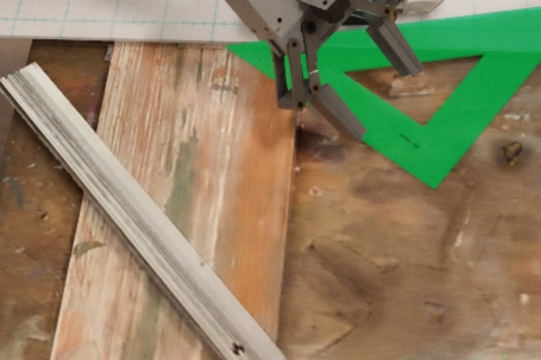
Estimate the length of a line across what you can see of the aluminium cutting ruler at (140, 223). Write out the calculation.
True size ≈ 4.1 cm
Opposite edges: (122, 238), (159, 208)
Apparent size = √((159 - 122)² + (238 - 208)²) = 48 px
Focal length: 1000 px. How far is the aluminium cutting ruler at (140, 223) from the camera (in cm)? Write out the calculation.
Depth = focal length · true size / apparent size = 1000 · 4.1 / 48 = 85.4 cm
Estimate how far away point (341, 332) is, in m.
0.810
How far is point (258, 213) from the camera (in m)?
0.859
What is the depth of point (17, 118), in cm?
94.4
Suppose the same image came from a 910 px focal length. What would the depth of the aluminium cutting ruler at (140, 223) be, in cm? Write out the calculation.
Depth = focal length · true size / apparent size = 910 · 4.1 / 48 = 77.7 cm
